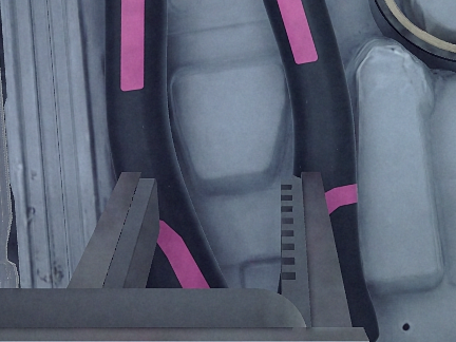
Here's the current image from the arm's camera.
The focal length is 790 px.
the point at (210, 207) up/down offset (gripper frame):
down 2.0 cm
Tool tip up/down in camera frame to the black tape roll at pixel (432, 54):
up
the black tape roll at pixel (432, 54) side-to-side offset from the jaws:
right 4.5 cm
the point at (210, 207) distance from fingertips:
3.9 cm
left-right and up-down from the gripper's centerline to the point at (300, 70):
right 1.5 cm / up 1.7 cm
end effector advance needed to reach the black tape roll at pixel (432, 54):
3.7 cm
